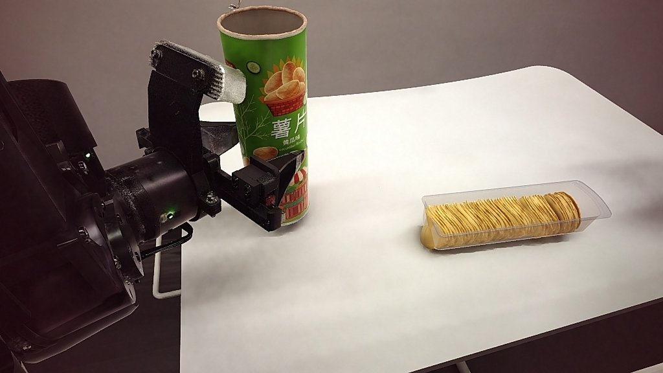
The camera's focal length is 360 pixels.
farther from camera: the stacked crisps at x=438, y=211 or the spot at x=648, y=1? The spot at x=648, y=1
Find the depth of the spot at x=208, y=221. 41.5 cm
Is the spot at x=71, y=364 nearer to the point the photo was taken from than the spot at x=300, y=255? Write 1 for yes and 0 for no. 0
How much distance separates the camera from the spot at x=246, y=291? 35.3 cm
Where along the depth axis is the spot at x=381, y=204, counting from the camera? 44.1 cm
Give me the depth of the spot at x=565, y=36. 105.0 cm
